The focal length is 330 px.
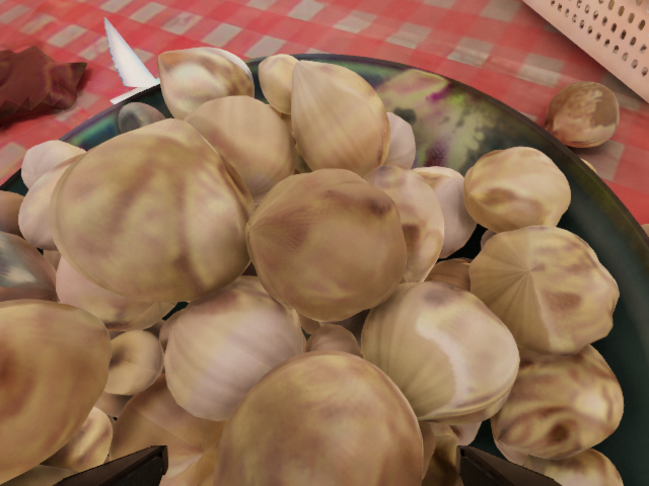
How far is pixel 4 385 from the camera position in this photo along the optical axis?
0.239 feet

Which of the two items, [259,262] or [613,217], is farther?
[613,217]

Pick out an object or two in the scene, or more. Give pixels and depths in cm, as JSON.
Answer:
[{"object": "garlic bulb", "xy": [340, 114], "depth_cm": 11.3}]

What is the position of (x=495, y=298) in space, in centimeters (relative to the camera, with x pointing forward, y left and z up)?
(10.4, -5.3, -1.7)

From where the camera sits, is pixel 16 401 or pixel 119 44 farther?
pixel 119 44

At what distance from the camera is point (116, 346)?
4.07 inches

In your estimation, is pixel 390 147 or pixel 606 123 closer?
pixel 390 147

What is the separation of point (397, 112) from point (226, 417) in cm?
15.3

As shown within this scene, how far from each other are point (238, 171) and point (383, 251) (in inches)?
2.28

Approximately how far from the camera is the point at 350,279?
0.083m

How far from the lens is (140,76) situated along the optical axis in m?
0.242

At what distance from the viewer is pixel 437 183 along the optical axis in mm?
138

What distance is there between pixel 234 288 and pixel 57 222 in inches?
1.76

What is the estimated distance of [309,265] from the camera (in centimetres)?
8.0

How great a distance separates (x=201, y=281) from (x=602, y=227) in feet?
0.436

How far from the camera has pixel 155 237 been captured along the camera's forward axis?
0.075 meters

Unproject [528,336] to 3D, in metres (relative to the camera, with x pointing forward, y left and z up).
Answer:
(0.100, -0.061, -0.028)

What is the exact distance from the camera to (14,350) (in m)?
0.076
